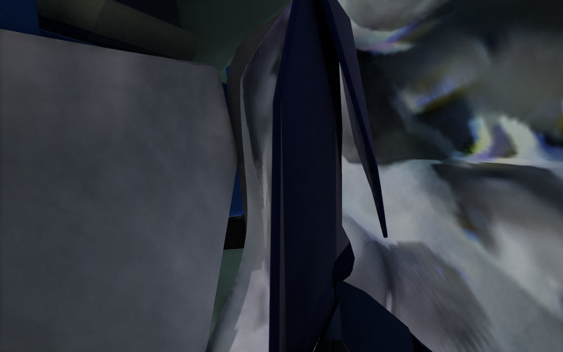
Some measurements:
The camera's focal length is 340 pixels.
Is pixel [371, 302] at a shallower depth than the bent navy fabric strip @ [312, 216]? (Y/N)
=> N.
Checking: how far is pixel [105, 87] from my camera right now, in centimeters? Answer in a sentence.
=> The depth of pixel [105, 87] is 28.7 centimeters.
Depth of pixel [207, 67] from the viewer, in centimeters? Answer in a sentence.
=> Pixel [207, 67] sits 36.9 centimeters from the camera.
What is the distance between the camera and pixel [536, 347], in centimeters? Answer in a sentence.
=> The z-distance from the camera to pixel [536, 347] is 14.5 centimeters.
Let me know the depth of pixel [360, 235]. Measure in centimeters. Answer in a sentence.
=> From the viewpoint of this photo, pixel [360, 235] is 22.1 centimeters away.
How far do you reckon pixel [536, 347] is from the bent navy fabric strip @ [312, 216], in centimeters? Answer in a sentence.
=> The real-world distance between pixel [536, 347] and the bent navy fabric strip @ [312, 216] is approximately 13.5 centimeters.
